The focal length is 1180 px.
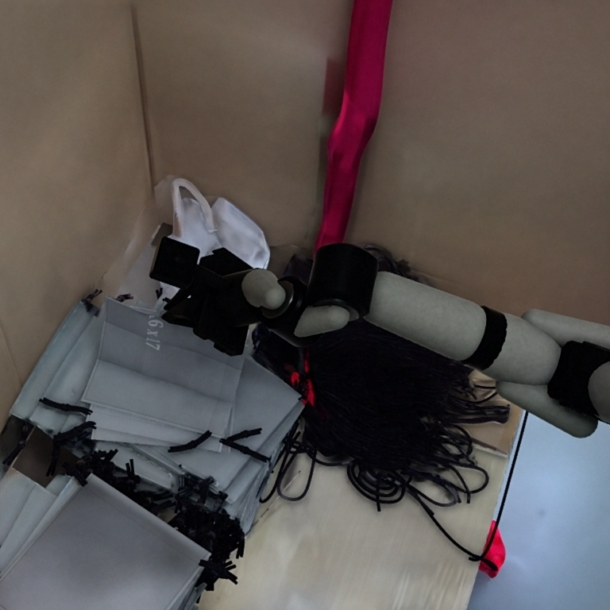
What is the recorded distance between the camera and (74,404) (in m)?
1.39

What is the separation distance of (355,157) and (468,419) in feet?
1.24

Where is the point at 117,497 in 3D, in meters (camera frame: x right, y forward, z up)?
(-0.200, 1.259, -0.206)

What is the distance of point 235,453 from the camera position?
1362mm

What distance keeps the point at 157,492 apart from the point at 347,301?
0.38m

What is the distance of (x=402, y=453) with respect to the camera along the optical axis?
1.47 metres

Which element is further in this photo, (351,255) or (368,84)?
(368,84)

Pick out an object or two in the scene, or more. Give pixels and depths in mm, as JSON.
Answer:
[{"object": "grey pouch", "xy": [117, 419], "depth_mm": 1364}, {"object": "magenta cloth strip", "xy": [365, 31], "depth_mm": 1190}]

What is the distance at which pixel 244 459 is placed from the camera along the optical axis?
1.36 meters

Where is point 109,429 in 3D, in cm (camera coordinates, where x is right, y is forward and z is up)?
(-22.5, 135.7, -14.3)

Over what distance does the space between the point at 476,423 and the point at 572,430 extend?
317 mm

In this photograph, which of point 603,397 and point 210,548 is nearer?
point 603,397

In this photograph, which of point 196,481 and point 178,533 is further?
point 196,481

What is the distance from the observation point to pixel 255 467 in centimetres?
136.7

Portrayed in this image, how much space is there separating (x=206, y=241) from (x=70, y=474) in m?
0.38

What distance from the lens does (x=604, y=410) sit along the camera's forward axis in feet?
3.77

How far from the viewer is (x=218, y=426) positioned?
1.37 meters

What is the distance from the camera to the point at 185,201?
1.55 meters
